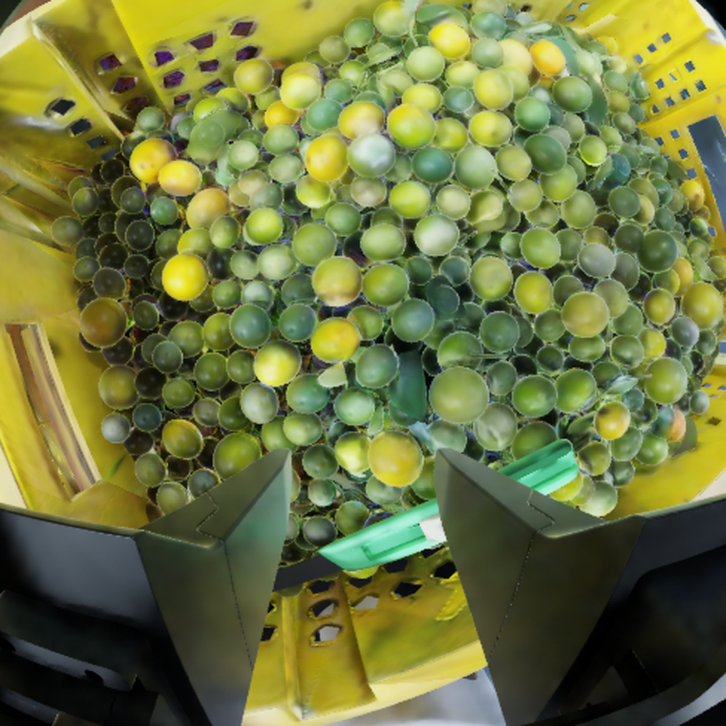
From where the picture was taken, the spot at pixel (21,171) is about 180 millimeters away.
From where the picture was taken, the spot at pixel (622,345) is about 205 millimeters away.
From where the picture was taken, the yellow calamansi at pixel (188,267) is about 205 millimeters away.
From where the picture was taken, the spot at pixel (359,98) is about 211 millimeters away.
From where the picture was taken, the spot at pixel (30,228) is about 208 millimeters away.
